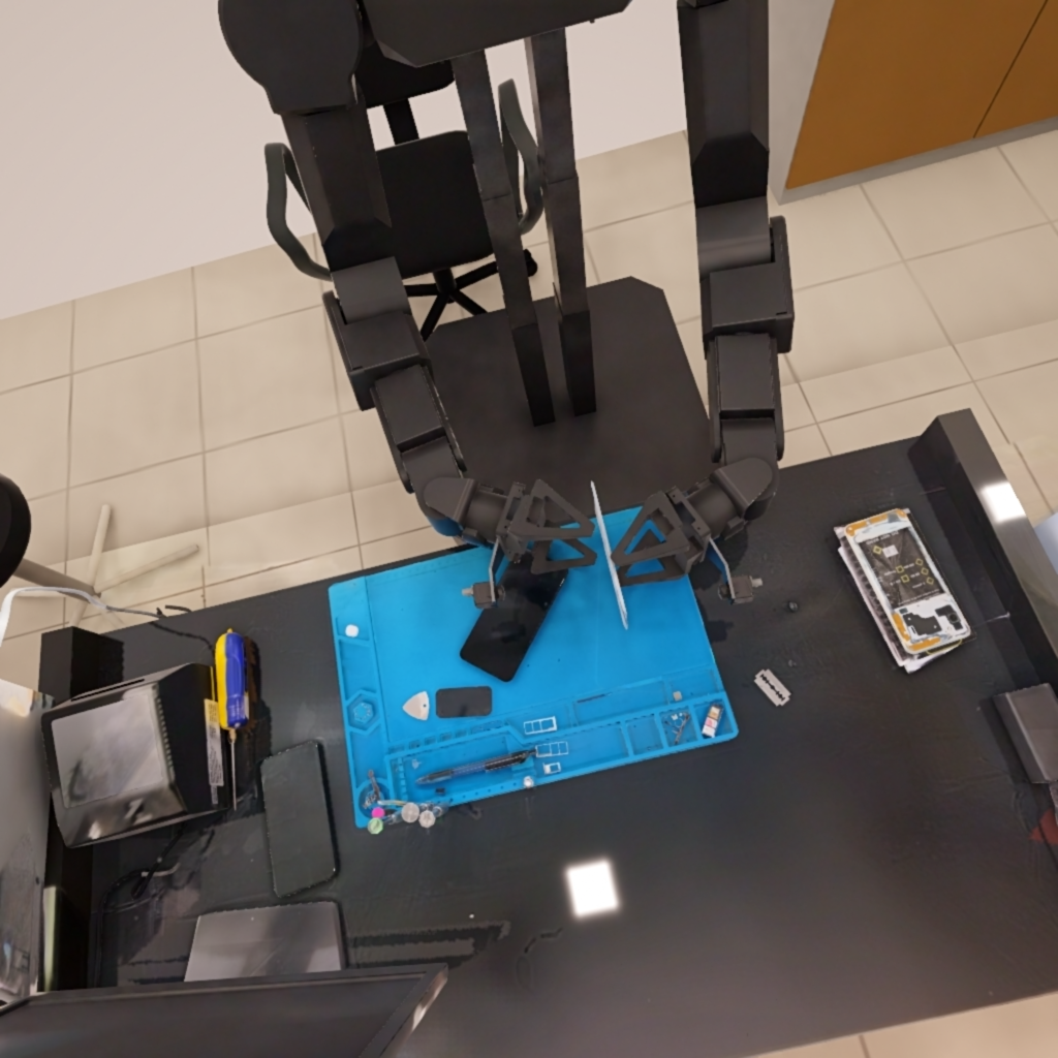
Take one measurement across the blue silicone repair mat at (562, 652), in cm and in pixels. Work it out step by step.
Actual size ≈ 45.6 cm
Opposite edges: (342, 705), (702, 619)
Size in the image = sqrt((702 - 342)^2 + (705 - 619)^2) = 370 px
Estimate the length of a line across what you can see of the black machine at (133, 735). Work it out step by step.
Actual size ≈ 16.7 cm
Opposite edges: (118, 683), (159, 827)
Size in the image = sqrt((159 - 118)^2 + (827 - 683)^2) = 150 px
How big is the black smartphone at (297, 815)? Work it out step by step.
Actual size ≈ 15.5 cm
Opposite edges: (290, 749), (306, 888)
Size in the image = sqrt((306 - 290)^2 + (888 - 749)^2) = 140 px
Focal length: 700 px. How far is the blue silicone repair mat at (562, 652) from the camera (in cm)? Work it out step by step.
Depth = focal length * actual size / size in the image = 700 * 45.6 / 370 = 86.3 cm
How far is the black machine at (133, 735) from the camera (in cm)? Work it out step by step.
Depth = focal length * actual size / size in the image = 700 * 16.7 / 150 = 77.9 cm
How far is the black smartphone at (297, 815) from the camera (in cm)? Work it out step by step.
Depth = focal length * actual size / size in the image = 700 * 15.5 / 140 = 77.5 cm
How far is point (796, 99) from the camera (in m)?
1.748
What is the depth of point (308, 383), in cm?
198.0
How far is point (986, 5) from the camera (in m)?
1.558
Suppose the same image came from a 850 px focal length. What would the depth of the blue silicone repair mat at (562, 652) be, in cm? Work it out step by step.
Depth = focal length * actual size / size in the image = 850 * 45.6 / 370 = 104.8 cm
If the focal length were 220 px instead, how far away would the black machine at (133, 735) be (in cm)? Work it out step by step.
Depth = focal length * actual size / size in the image = 220 * 16.7 / 150 = 24.5 cm
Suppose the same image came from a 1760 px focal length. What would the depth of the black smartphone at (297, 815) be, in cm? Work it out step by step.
Depth = focal length * actual size / size in the image = 1760 * 15.5 / 140 = 194.9 cm
